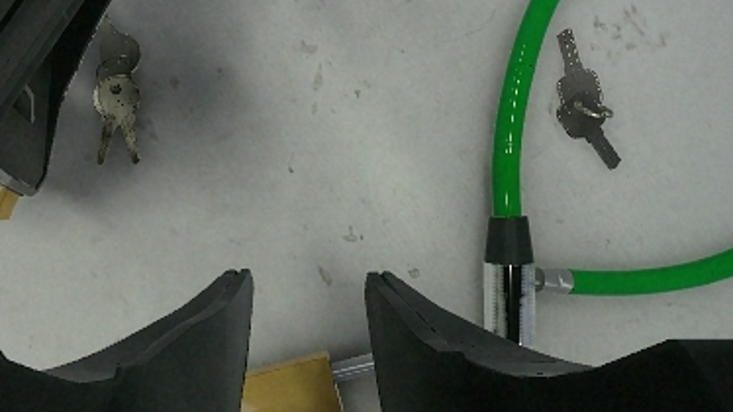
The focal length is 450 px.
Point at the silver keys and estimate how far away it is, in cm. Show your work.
Location: (112, 106)
Endpoints: (94, 89), (136, 89)
Span in pixels = 136 − 94 = 42 px
True span ≈ 2.1 cm
Distance = focal length × true span / span in pixels = 450 × 2.1 / 42 = 22.5 cm
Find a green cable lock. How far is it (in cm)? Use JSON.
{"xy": [504, 305], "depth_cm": 20.7}
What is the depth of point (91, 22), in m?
0.141
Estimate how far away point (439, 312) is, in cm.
10.3
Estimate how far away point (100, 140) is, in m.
0.222
